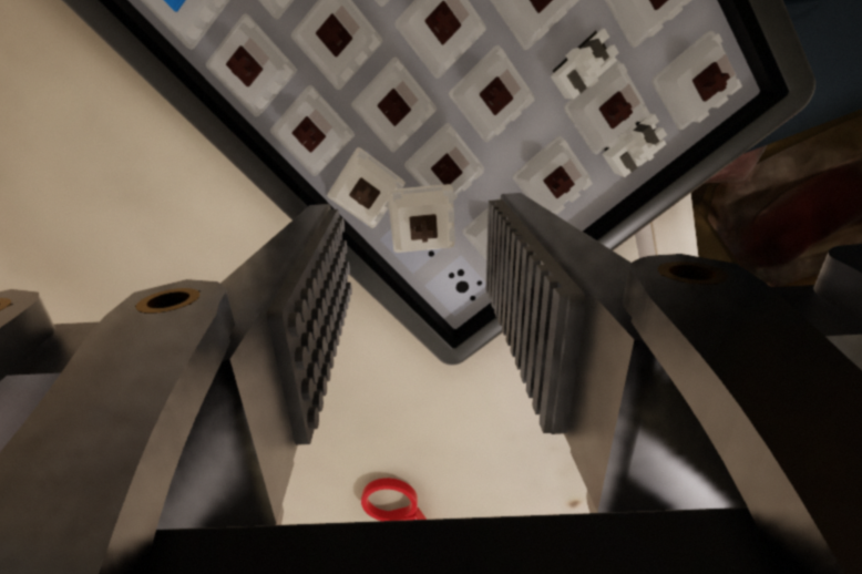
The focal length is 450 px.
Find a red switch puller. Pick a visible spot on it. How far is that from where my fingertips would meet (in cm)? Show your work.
Where the fingertips would meet: pixel (417, 251), depth: about 10.5 cm
Red switch puller: pixel (394, 515), depth: about 21.2 cm
Ahead = object depth - fingertip depth = 21.2 - 10.5 = 10.7 cm
Right of the fingertips: about -0.7 cm
Down from the fingertips: about 10.5 cm
Straight-line distance = sqrt(ahead^2 + right^2 + down^2) = sqrt(10.7^2 + (-0.7)^2 + 10.5^2) = 15.0 cm
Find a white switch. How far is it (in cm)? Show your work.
Location: (432, 228)
Edge pixels: (390, 221), (454, 215)
Apparent span = sqrt((454 - 390)^2 + (221 - 215)^2) = 64 px
Actual span: about 1.5 cm
Depth = focal length * actual span / apparent span = 450 * 1.5 / 64 = 10.5 cm
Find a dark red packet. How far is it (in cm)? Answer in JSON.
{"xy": [830, 197], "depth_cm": 91.2}
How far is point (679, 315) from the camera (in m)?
0.036
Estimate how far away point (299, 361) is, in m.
0.059
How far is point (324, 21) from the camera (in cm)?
9.7
